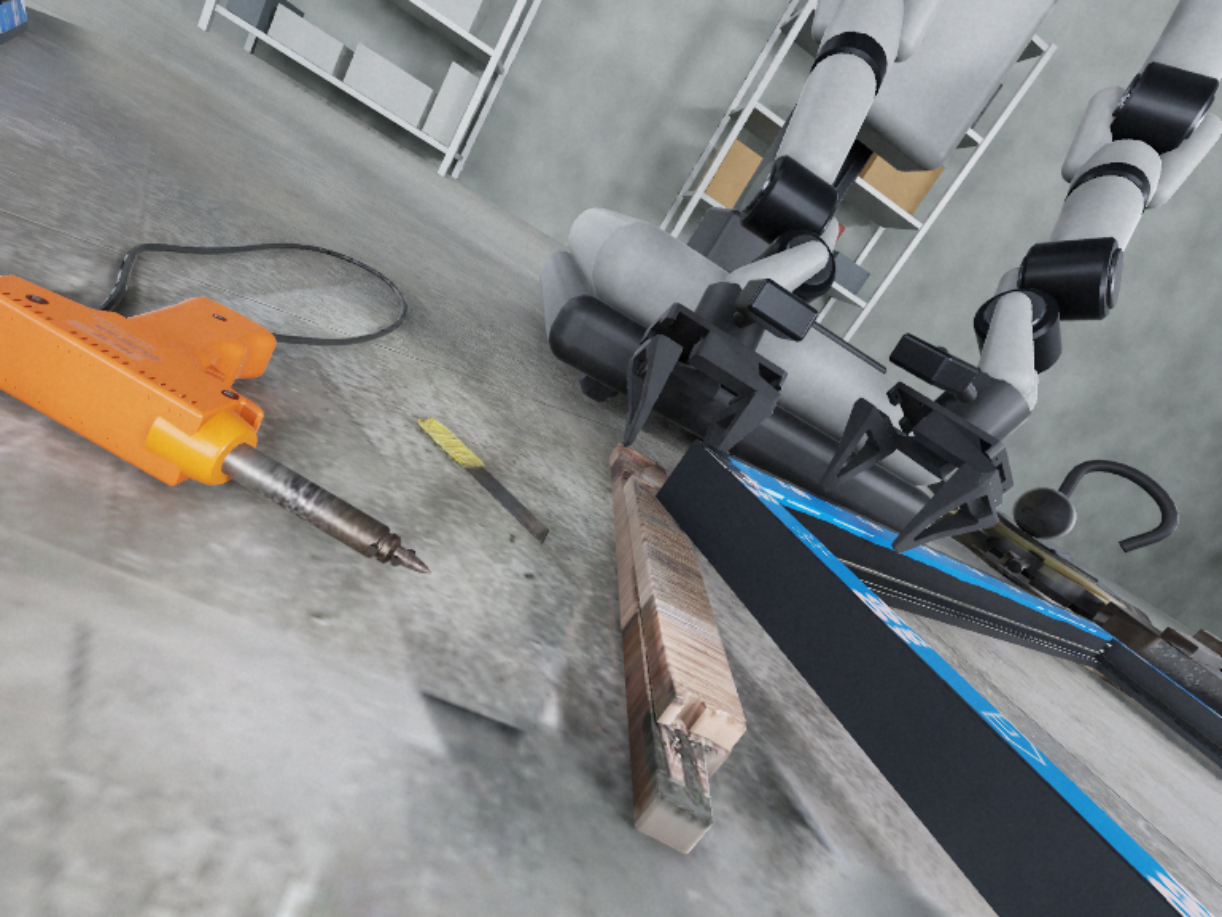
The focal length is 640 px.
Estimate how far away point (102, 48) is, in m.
0.948
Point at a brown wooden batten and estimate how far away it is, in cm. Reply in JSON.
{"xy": [669, 709], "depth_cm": 24.1}
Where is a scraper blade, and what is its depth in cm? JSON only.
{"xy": [529, 521], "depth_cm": 36.7}
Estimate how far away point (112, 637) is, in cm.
17.5
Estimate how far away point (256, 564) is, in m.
0.227
